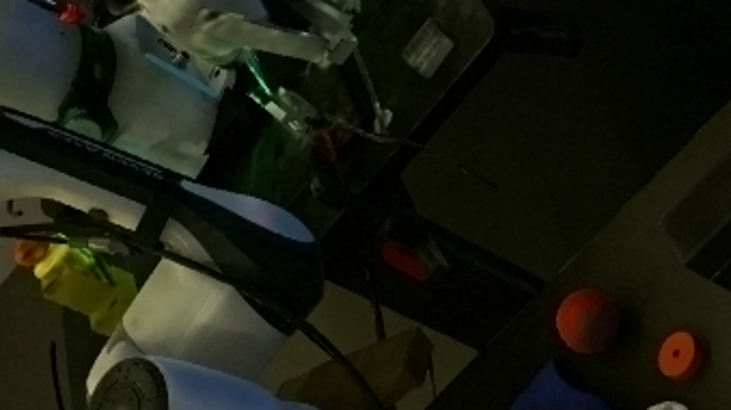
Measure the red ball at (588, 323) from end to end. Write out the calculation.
True size ~ 4.7 cm
Endpoints: (574, 293), (601, 349)
Size in pixels = sqrt((601 - 574)**2 + (349 - 293)**2) = 62 px
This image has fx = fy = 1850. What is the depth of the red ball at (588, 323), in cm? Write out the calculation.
Distance = focal length * true size / size in pixels = 1850 * 4.7 / 62 = 140.2 cm
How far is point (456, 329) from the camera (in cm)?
186.7
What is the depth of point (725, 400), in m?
1.323
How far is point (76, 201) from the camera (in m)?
1.139
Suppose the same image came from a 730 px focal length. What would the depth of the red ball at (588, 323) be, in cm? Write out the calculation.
Distance = focal length * true size / size in pixels = 730 * 4.7 / 62 = 55.3 cm
